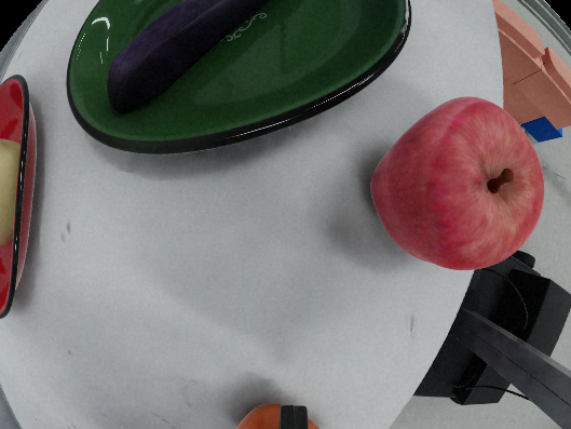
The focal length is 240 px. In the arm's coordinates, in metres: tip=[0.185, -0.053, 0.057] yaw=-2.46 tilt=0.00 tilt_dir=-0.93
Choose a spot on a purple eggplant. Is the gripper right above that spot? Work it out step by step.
Purple eggplant: at (196, 31)
Where the gripper would land: (293, 378)
Error right in the image ~ -0.051 m
Error up in the image ~ 0.199 m
Image right, in the arm's axes = (cos(yaw), sin(yaw)) = (cos(-2.46), sin(-2.46)) = (-0.777, -0.630)
Image up, in the arm's axes = (-sin(yaw), cos(yaw)) = (0.630, -0.777)
Move = error right * image right + error up * image up = -0.051 * (-0.777, -0.630) + 0.199 * (0.630, -0.777) = (0.165, -0.122) m
Target = tip + move = (0.185, -0.053) + (0.165, -0.122) = (0.350, -0.175) m
Distance to move = sqrt(0.165**2 + (-0.122)**2) = 0.205 m
Lined up (within 0.02 m)? 0.205 >= 0.02, so no
